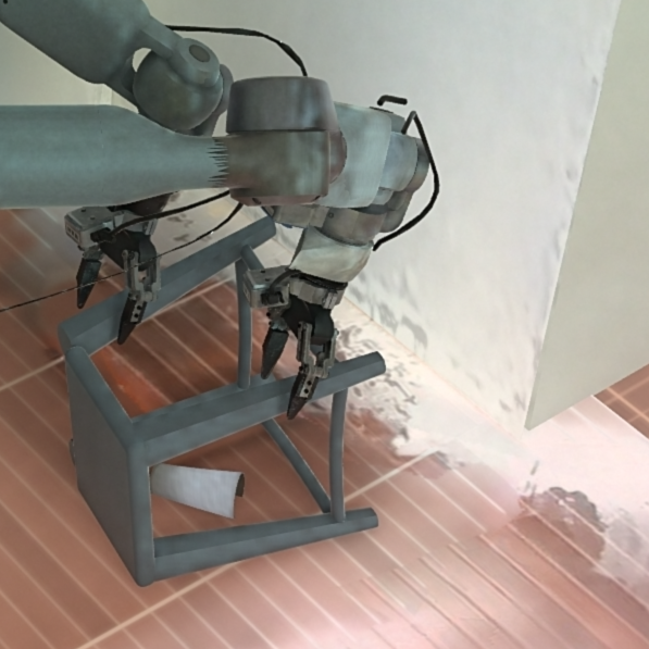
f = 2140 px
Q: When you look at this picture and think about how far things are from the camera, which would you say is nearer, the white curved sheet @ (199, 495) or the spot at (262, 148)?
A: the spot at (262, 148)
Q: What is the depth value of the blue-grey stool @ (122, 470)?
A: approx. 2.33 m
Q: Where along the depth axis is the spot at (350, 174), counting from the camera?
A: approx. 2.02 m
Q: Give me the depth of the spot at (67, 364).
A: approx. 2.39 m
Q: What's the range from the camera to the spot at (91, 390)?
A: approx. 2.35 m
